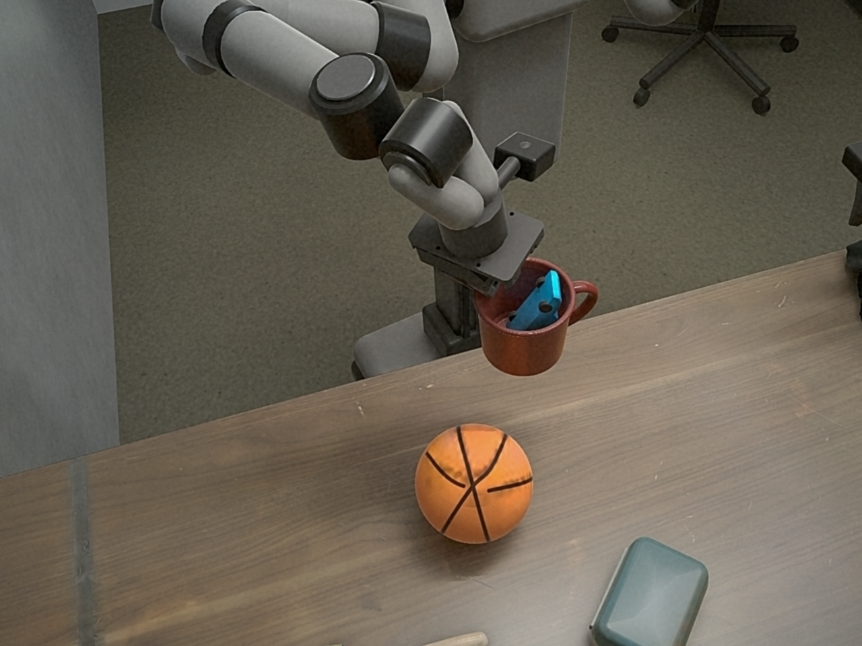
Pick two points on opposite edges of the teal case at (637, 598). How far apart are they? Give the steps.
Physical span: about 8.3 cm
Edge pixels: (607, 585), (693, 624)
Span in the image = sqrt((693 - 607)^2 + (624 - 585)^2) = 94 px
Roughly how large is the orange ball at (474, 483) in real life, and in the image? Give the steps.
Physical span: about 11.4 cm
Edge pixels: (474, 423), (474, 543)
Span in the image = 543 - 423 = 120 px
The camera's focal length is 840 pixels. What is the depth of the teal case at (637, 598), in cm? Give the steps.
Distance = focal length * physical span / span in the image = 840 * 8.3 / 94 = 74.2 cm
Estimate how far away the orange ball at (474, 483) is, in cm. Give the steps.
Distance = focal length * physical span / span in the image = 840 * 11.4 / 120 = 79.8 cm
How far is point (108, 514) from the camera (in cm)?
89.8
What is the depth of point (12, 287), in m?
1.524
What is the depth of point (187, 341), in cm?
216.0
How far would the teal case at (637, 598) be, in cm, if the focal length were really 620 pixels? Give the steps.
Distance = focal length * physical span / span in the image = 620 * 8.3 / 94 = 54.7 cm
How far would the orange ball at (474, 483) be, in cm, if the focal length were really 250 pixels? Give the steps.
Distance = focal length * physical span / span in the image = 250 * 11.4 / 120 = 23.8 cm
